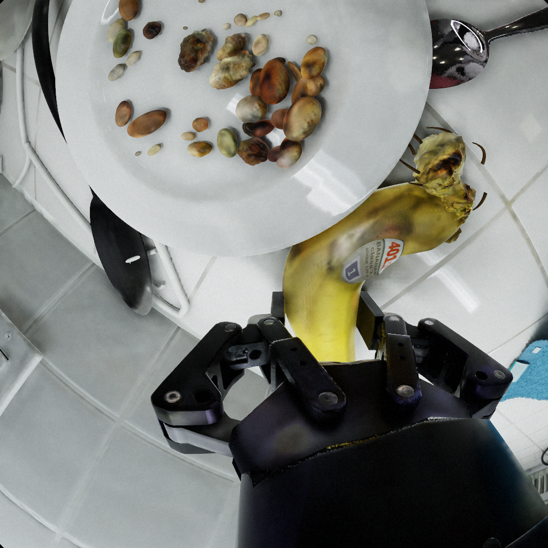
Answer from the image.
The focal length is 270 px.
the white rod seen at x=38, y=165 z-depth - 16.8 cm.
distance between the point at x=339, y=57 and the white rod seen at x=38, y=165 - 26.8 cm.
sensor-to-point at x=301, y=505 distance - 3.2 cm.
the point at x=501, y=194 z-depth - 10.1 cm.
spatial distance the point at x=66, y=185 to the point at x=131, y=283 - 11.4 cm.
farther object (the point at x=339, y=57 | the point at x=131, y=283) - The point at x=131, y=283.
